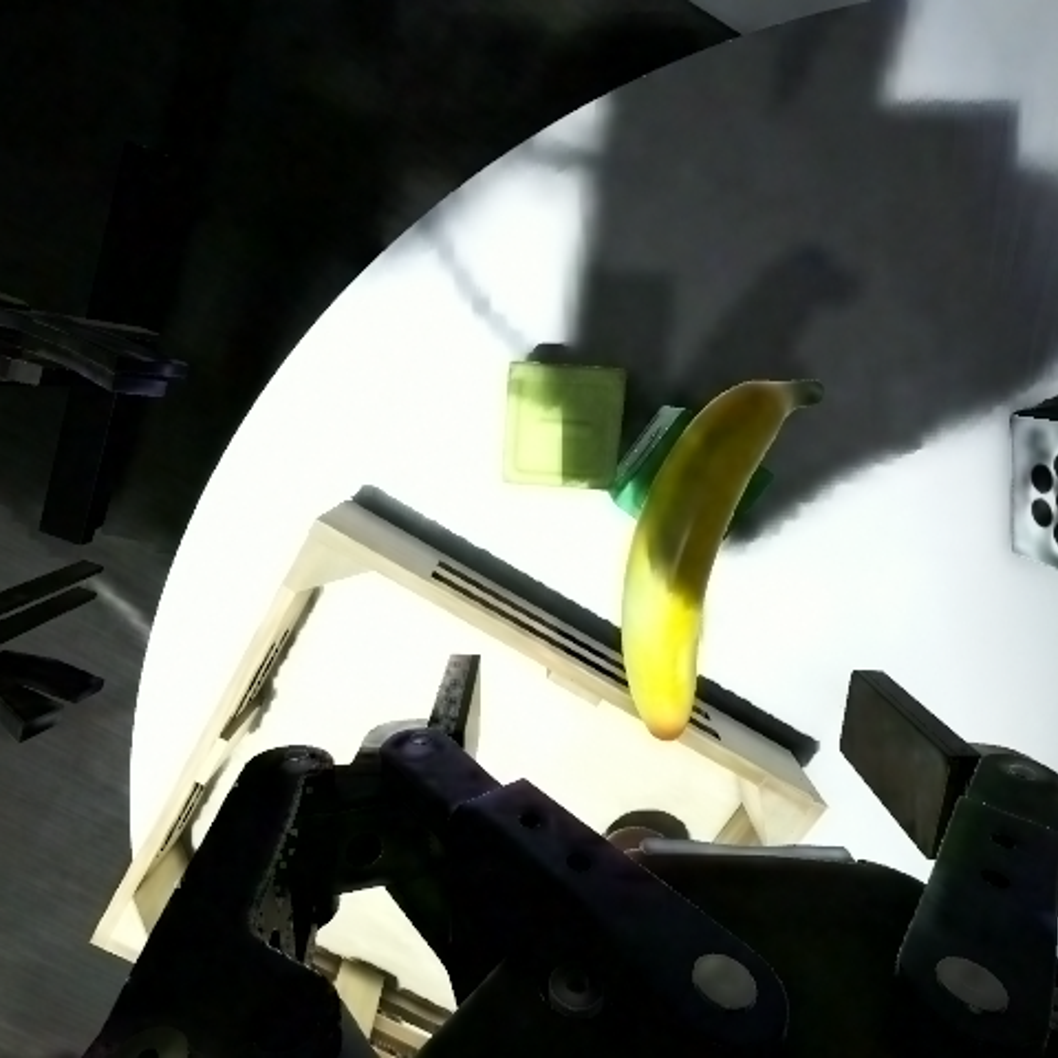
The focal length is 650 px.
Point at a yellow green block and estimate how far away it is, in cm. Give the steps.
Position in the image: (578, 430)
Edge pixels: (558, 487), (567, 363)
Size in pixels = sqrt((567 - 558)**2 + (487 - 363)**2) = 124 px
True size ~ 5.5 cm
Depth = focal length * true size / size in pixels = 650 * 5.5 / 124 = 28.8 cm
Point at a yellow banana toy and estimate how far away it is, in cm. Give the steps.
Position in the image: (684, 558)
Edge pixels: (632, 693), (761, 381)
Size in pixels = sqrt((761 - 632)**2 + (693 - 381)**2) = 338 px
True size ~ 14.7 cm
Depth = focal length * true size / size in pixels = 650 * 14.7 / 338 = 28.3 cm
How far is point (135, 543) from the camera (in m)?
1.119
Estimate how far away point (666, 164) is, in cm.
32.1
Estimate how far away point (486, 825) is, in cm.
8.2
